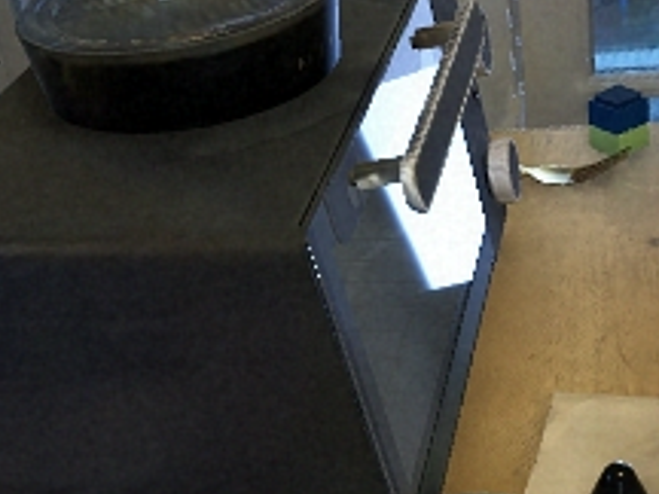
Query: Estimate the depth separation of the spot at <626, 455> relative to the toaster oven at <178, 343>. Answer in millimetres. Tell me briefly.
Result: The spot at <626, 455> is 134 mm farther back.
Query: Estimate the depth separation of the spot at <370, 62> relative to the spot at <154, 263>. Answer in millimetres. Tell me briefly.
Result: The spot at <370, 62> is 128 mm farther back.
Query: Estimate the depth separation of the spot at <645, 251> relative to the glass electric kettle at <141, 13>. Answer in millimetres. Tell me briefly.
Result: The spot at <645, 251> is 277 mm farther back.
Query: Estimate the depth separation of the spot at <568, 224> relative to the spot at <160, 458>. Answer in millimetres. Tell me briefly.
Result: The spot at <568, 224> is 325 mm farther back.
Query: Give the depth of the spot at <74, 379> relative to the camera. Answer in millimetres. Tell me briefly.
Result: 545 mm, roughly.
